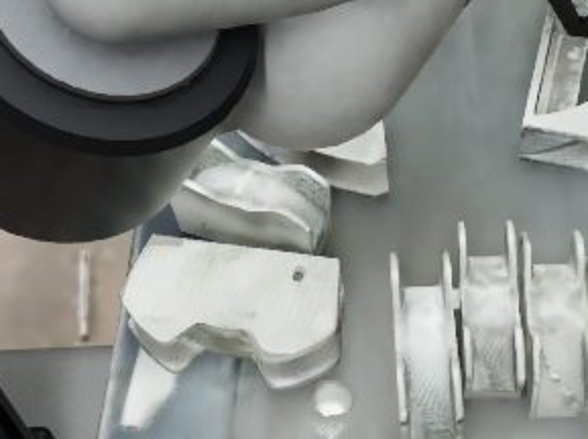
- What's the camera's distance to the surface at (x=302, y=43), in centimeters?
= 33.3
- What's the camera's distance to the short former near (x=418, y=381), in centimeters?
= 59.1
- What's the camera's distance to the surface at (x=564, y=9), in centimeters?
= 68.2
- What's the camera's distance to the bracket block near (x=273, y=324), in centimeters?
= 62.2
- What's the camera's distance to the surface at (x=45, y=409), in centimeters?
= 147.4
